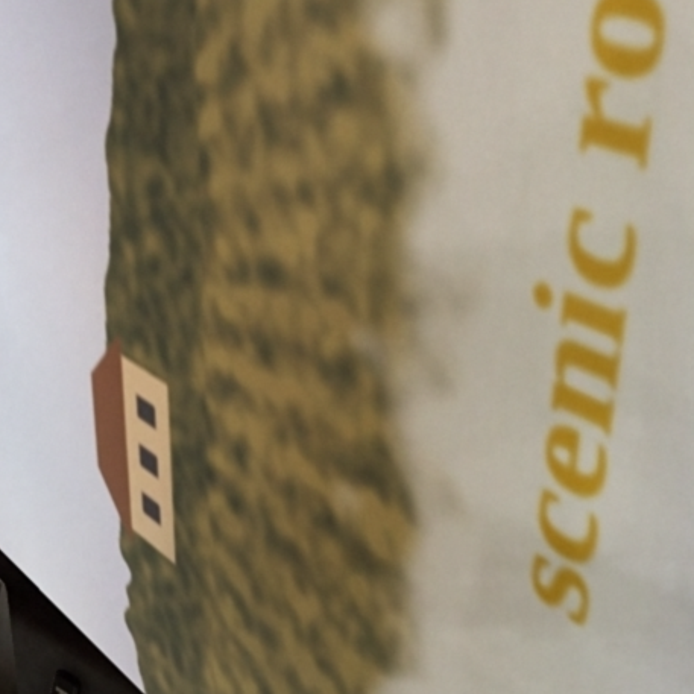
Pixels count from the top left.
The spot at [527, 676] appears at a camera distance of 8.4 cm.
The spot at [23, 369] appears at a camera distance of 13.5 cm.
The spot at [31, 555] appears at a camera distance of 14.7 cm.
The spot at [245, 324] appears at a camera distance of 10.0 cm.
